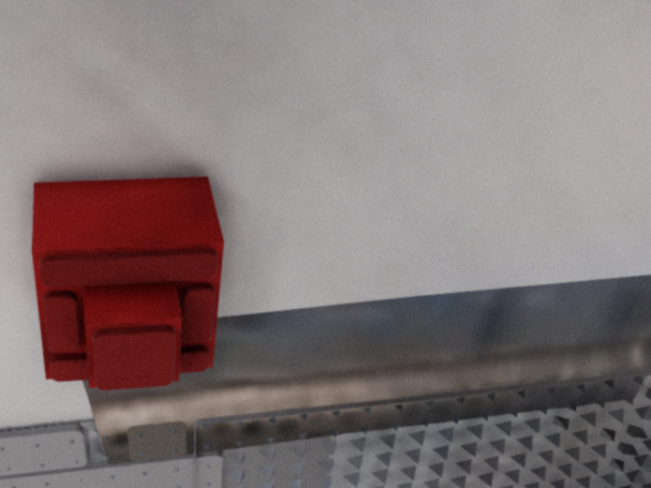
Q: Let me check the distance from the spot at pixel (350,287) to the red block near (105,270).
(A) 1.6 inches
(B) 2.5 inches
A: (B) 2.5 inches
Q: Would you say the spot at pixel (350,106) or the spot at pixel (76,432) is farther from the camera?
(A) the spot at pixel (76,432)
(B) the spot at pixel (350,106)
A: (A) the spot at pixel (76,432)
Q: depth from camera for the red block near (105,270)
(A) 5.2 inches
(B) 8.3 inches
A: (A) 5.2 inches
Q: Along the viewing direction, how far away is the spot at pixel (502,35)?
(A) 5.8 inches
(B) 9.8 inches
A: (A) 5.8 inches
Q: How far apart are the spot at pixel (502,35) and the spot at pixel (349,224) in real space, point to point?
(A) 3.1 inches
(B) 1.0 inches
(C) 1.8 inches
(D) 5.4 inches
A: (C) 1.8 inches
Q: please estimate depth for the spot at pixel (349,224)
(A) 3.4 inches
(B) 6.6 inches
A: (B) 6.6 inches
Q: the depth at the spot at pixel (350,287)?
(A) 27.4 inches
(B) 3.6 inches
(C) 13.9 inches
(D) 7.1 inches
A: (D) 7.1 inches
